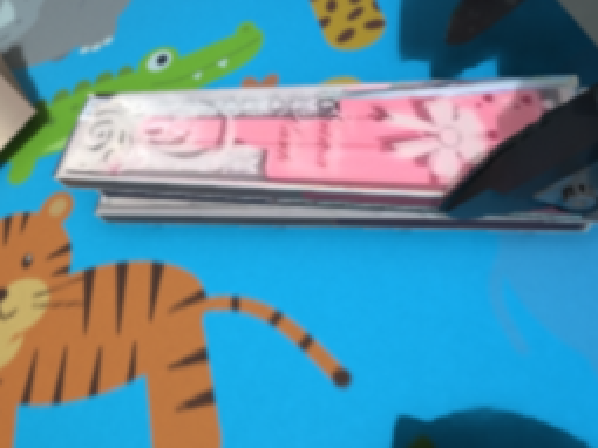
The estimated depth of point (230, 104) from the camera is 19.6 cm.
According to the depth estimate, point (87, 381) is 19.7 cm from the camera.
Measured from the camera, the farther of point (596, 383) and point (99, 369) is point (99, 369).
